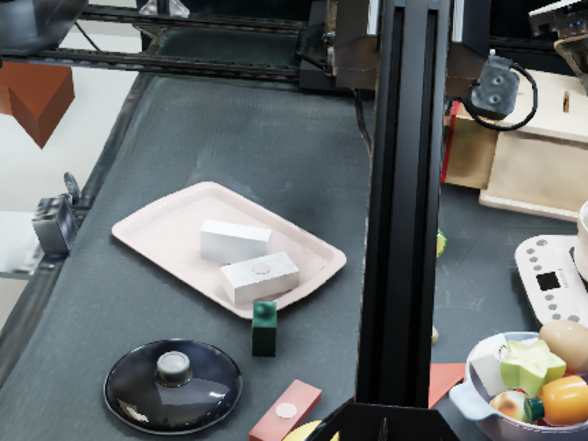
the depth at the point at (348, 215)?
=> about 1031 millimeters
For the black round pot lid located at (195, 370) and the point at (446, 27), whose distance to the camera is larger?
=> the black round pot lid located at (195, 370)
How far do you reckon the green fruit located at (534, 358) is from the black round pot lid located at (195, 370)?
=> about 285 millimeters
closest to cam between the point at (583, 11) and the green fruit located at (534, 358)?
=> the green fruit located at (534, 358)
